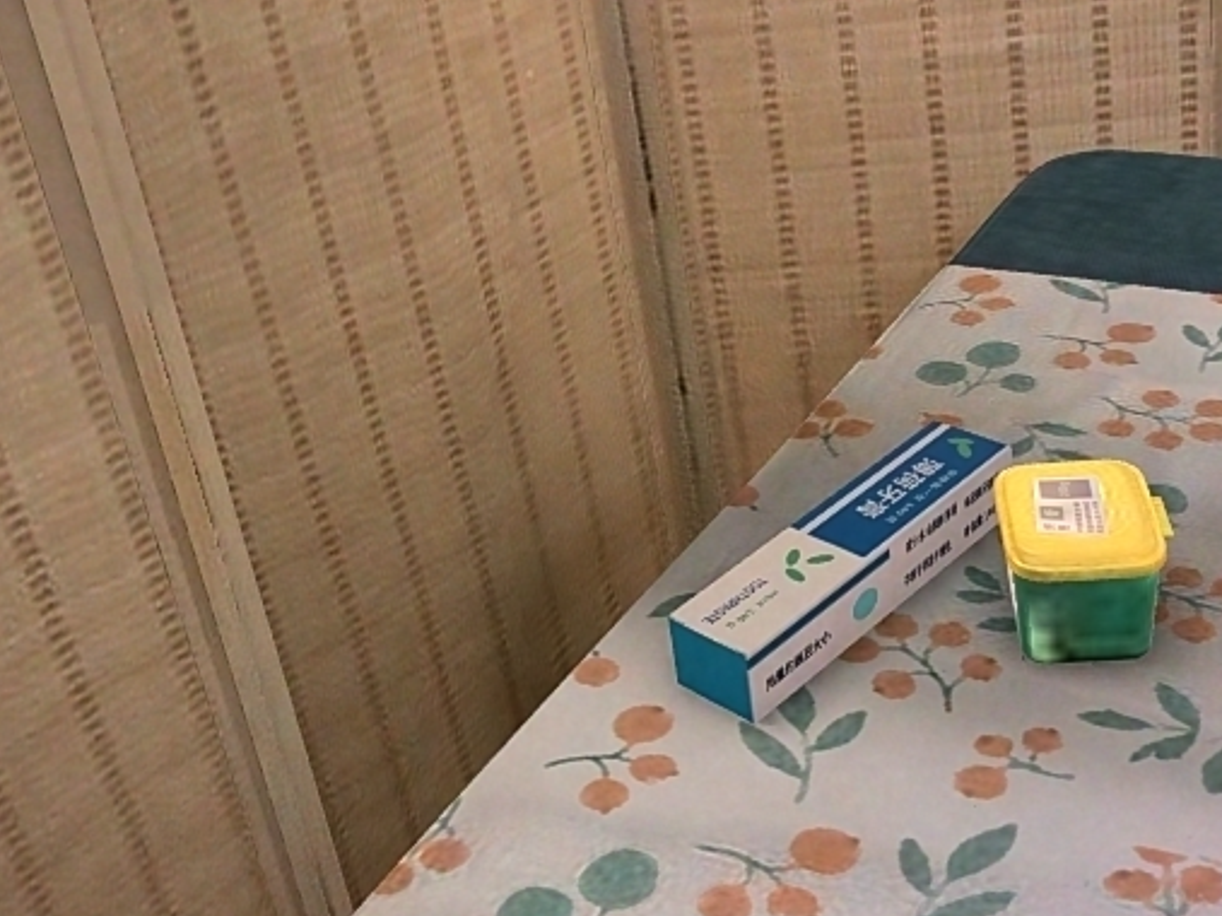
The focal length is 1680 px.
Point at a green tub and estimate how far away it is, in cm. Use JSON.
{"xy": [1088, 630], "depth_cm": 78.9}
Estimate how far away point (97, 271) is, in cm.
105.8
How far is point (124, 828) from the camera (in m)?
1.162
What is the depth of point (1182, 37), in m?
1.363
